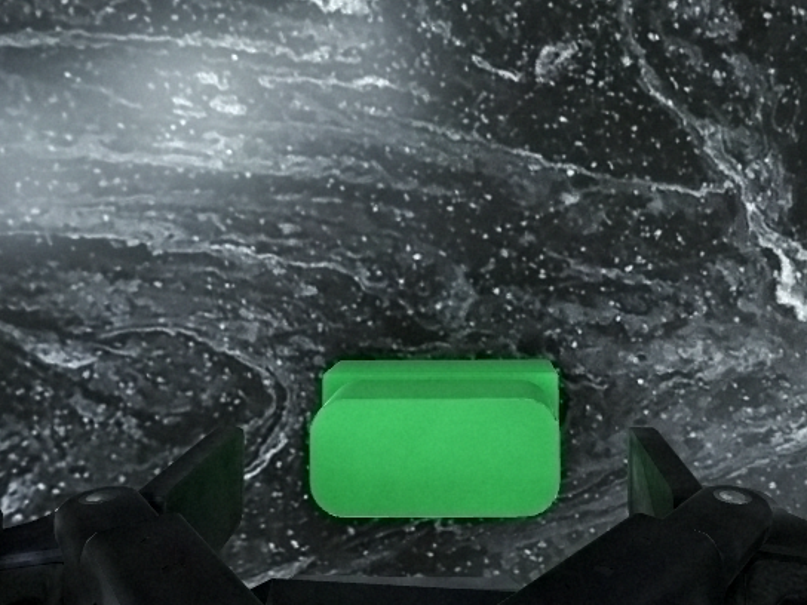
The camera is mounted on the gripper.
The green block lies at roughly 15.6 cm from the camera.
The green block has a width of 6.0 cm.
